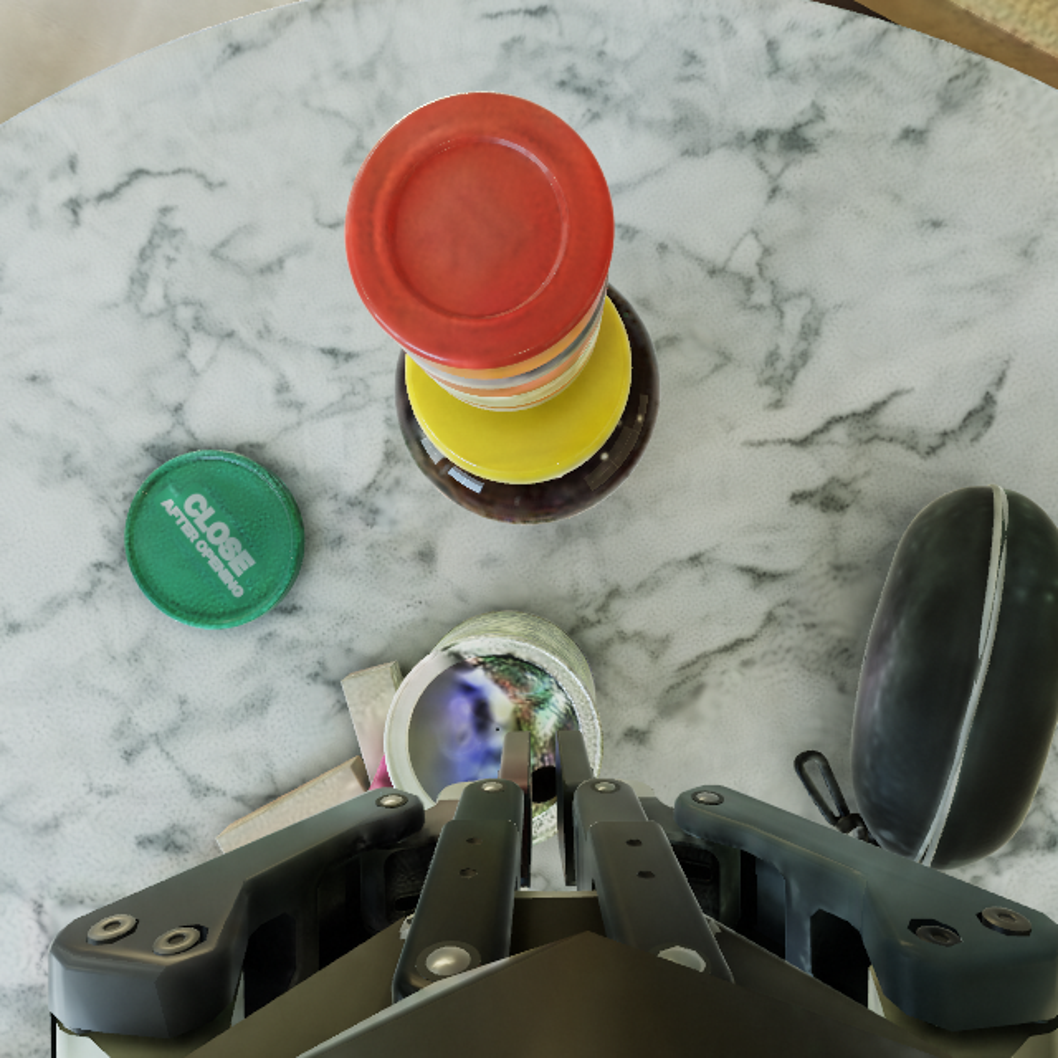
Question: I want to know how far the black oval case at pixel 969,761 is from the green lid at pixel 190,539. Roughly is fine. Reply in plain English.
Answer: Somewhere around 34 cm.

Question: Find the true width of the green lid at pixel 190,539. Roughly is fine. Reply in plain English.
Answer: That'd be about 9 cm.

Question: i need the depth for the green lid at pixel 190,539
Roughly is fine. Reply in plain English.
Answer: Roughly 33 cm.

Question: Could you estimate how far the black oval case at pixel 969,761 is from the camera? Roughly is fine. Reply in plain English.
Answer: The camera is 25 cm from the black oval case at pixel 969,761.

